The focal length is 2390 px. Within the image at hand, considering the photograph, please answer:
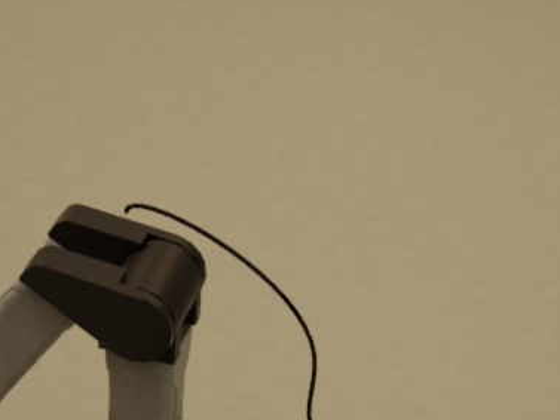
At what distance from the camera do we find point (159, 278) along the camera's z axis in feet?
6.024

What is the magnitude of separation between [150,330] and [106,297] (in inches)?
1.66

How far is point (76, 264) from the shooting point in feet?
6.003

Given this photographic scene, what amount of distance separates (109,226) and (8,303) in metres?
0.100

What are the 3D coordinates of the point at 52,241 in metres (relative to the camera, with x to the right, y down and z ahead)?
(-0.179, 0.025, 1.886)

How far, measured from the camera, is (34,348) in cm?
189.5

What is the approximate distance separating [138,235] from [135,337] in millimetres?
88

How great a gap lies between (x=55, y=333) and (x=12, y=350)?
4.7cm

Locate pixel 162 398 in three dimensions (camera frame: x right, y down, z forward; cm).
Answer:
(-9.2, 14.8, 188.5)

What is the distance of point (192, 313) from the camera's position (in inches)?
74.43

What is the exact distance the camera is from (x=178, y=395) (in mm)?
1907

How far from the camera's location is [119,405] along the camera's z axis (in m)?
1.904

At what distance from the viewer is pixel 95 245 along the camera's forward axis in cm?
187.8

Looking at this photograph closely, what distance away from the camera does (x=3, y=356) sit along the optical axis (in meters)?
1.910

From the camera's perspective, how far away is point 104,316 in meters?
1.830

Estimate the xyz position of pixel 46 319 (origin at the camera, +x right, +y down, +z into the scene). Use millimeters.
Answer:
(-182, 86, 1871)
